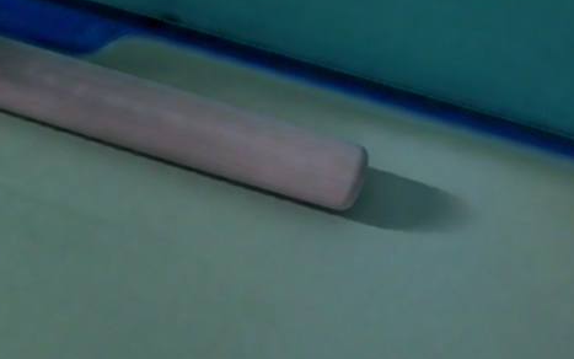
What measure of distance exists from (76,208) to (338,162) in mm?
95

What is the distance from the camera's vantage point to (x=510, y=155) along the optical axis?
274 millimetres

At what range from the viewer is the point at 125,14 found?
0.28 m

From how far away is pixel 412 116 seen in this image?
278 millimetres

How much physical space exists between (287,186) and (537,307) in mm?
95

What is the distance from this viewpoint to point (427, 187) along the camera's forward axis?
256 mm

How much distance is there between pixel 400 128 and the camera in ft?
0.89

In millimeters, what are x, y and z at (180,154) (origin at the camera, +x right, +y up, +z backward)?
(-39, 9, -224)

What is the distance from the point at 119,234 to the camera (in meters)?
0.21

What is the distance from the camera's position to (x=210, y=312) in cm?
20.4

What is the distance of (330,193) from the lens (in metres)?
0.22

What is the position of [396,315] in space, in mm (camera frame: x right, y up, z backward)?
(36, -46, -219)

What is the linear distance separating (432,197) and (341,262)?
0.05 metres
